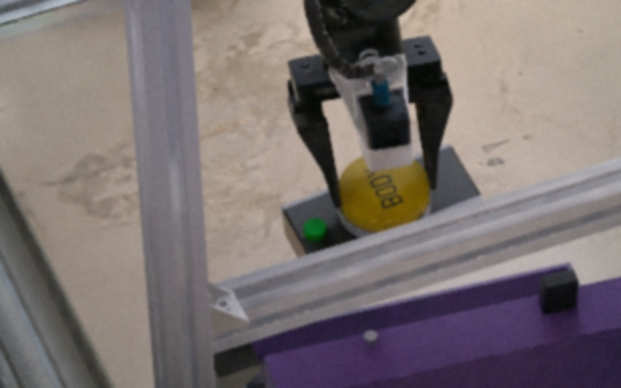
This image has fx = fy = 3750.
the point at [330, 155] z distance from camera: 2.6 meters
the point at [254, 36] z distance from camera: 3.0 meters
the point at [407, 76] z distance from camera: 2.6 meters
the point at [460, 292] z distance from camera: 2.7 meters
